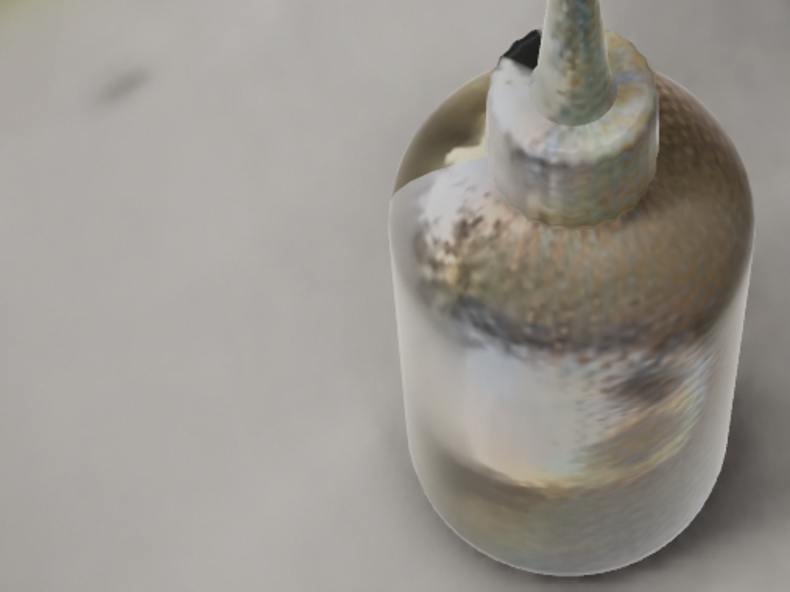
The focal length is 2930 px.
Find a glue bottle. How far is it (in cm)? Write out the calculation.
Position in the image: (529, 337)
Edges: (397, 320), (743, 323)
Apparent span = sqrt((743 - 397)^2 + (323 - 320)^2) = 346 px
Real span ≈ 5.7 cm
Distance = focal length * real span / apparent span = 2930 * 5.7 / 346 = 48.3 cm
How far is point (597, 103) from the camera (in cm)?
44.1
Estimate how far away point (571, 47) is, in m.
0.427
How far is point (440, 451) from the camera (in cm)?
51.5
